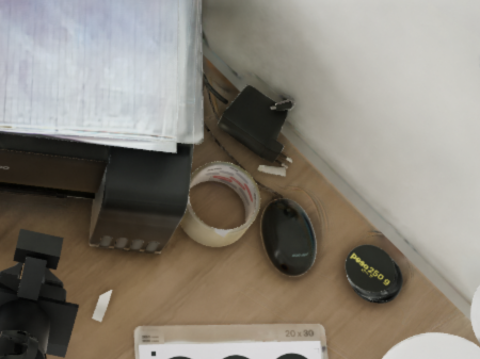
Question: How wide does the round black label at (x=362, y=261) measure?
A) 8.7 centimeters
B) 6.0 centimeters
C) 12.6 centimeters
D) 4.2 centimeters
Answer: B

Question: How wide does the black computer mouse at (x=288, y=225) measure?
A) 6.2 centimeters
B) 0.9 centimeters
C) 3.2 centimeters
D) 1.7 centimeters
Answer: A

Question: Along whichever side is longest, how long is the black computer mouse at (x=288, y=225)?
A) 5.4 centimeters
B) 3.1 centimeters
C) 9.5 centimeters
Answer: C

